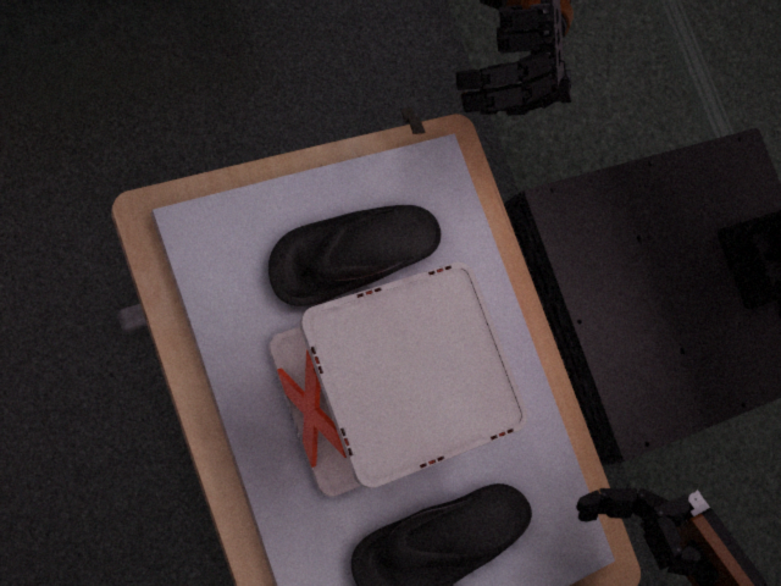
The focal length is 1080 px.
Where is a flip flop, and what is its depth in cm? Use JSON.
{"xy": [411, 238], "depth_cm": 161.5}
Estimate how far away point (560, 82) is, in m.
1.607
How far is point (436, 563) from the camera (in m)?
1.477
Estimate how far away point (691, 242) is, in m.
2.130
